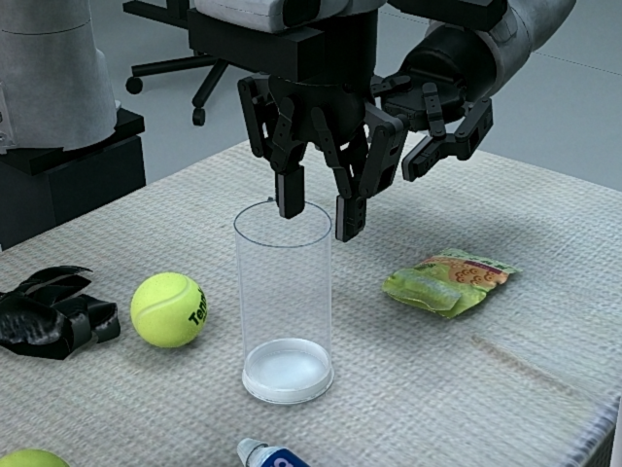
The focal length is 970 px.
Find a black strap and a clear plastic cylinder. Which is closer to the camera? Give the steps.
Black strap: pixel (42, 308), depth ≈ 82.9 cm
Clear plastic cylinder: pixel (265, 248), depth ≈ 70.9 cm
Compare the depths: 70.9 < 82.9
Closer to the camera: clear plastic cylinder
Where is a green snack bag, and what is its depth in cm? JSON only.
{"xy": [431, 279], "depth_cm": 91.0}
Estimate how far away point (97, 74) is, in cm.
117.9
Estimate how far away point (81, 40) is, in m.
1.136
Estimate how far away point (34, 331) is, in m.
0.823
